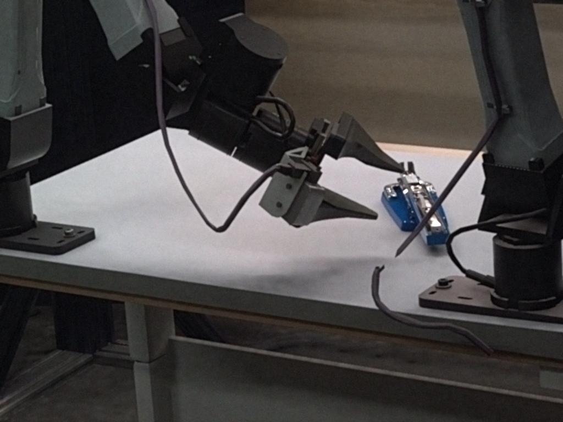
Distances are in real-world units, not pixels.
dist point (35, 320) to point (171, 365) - 1.36 m
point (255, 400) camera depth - 2.39 m
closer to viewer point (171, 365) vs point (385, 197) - Point (385, 197)
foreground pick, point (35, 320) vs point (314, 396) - Point (314, 396)
